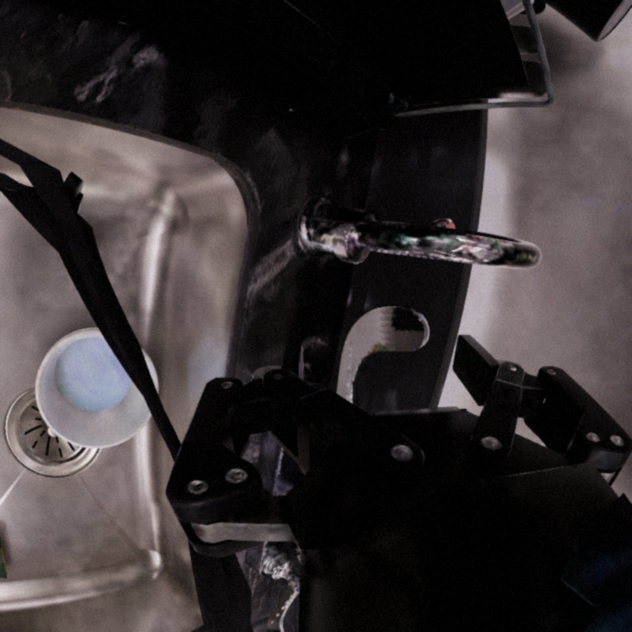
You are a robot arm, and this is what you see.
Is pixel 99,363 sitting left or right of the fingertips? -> left
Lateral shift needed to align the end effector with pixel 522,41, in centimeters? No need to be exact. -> 11 right
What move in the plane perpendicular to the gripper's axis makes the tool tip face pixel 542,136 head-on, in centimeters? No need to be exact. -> 15 right; 15 up
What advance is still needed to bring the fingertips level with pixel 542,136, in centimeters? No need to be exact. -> 7
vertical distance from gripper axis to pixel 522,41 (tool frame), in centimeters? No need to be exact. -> 21 up
